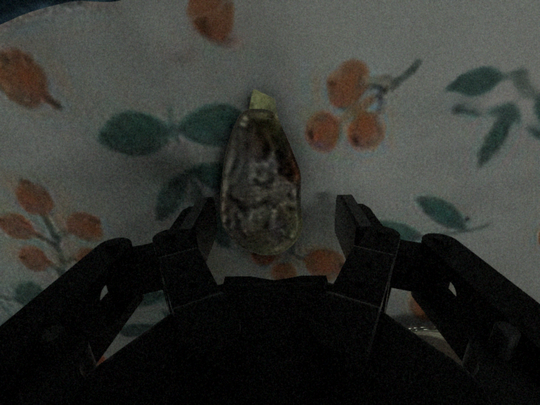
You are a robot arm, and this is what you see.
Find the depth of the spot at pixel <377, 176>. 16.4 cm.
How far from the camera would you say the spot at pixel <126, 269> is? 10.4 cm.
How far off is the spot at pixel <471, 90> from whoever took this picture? 14.7 cm.
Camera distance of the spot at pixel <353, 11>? 13.4 cm.
